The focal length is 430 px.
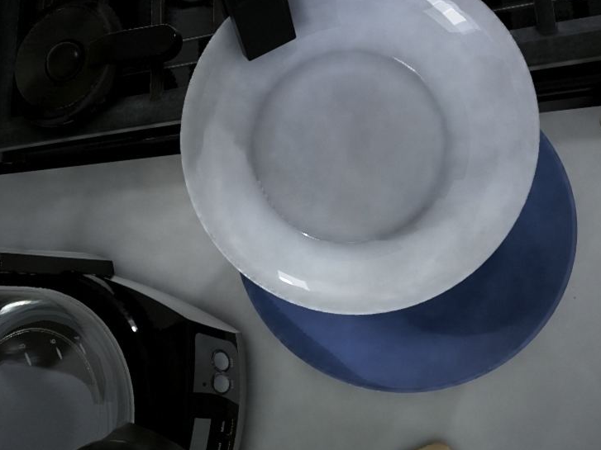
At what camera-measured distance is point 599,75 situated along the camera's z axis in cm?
28.9

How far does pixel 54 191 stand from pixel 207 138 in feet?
0.811

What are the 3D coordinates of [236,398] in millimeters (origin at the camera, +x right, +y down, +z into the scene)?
(-41, 110, 276)

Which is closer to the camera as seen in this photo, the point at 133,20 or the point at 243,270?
the point at 243,270

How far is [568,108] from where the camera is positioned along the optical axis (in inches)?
12.95

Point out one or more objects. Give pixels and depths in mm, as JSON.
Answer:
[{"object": "white dish", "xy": [374, 122], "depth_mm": 197}]

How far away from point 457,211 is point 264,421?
194mm

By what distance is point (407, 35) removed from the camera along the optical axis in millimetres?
182

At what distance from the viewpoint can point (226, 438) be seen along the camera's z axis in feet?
0.882

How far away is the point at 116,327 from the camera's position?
26.3 cm

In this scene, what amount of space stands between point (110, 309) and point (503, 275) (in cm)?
23.7

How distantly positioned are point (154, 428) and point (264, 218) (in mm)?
151

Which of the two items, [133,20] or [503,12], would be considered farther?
[133,20]

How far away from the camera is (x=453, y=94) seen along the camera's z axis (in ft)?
0.613

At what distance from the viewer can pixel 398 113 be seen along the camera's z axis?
196 millimetres

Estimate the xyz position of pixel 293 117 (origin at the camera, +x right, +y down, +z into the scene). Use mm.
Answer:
(-4, -49, 198)

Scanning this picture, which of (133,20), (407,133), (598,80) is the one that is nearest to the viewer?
(407,133)

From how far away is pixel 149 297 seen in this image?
27.3cm
